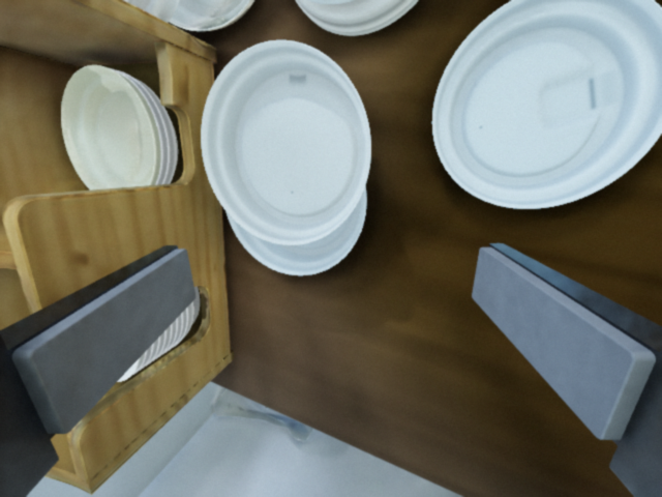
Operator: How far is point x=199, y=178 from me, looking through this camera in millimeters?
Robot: About 176 millimetres.
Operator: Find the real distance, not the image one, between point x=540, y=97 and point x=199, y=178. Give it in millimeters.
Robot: About 181 millimetres.
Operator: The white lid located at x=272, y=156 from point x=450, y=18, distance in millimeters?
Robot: About 104 millimetres.
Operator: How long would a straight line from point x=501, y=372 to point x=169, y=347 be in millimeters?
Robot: About 221 millimetres.
